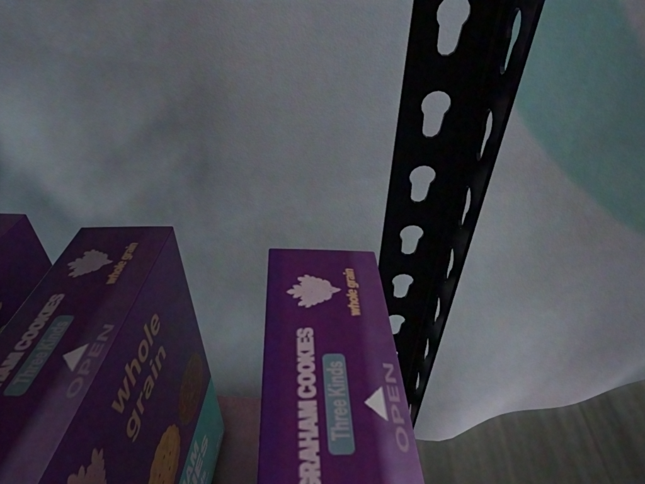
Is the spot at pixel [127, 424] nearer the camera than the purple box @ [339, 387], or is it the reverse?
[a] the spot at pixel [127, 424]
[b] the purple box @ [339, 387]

b

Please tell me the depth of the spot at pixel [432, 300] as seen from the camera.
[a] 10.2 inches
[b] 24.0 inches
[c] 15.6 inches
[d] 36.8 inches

a

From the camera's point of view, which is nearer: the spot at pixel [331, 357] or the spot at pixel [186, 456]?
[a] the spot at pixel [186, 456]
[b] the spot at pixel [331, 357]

b

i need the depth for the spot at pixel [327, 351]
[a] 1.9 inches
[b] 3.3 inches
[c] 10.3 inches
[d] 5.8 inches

d

